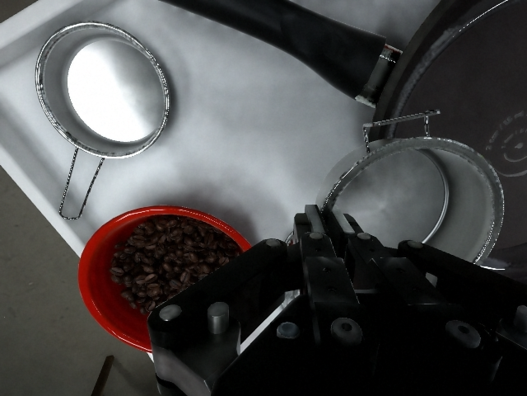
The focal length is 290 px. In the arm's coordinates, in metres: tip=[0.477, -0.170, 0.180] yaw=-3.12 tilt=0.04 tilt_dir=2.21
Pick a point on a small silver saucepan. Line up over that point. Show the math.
Small silver saucepan: pixel (96, 65)
Where the gripper would land: (294, 165)
Error right in the picture ≈ -0.163 m
Error up in the picture ≈ 0.084 m
Picture right, in the arm's axes = (cos(yaw), sin(yaw)) = (cos(-3.12), sin(-3.12)) = (-1.000, -0.022)
Picture up, in the arm's axes = (-sin(yaw), cos(yaw)) = (0.022, -1.000)
Move = error right × picture right + error up × picture up = -0.163 × (-1.000, -0.022) + 0.084 × (0.022, -1.000) = (0.165, -0.080) m
Target = tip + move = (0.477, -0.170) + (0.165, -0.080) = (0.642, -0.250) m
Length of the move = √(0.165² + (-0.080)²) = 0.183 m
Already lined up (within 0.02 m)? 0.183 ≥ 0.02, so no
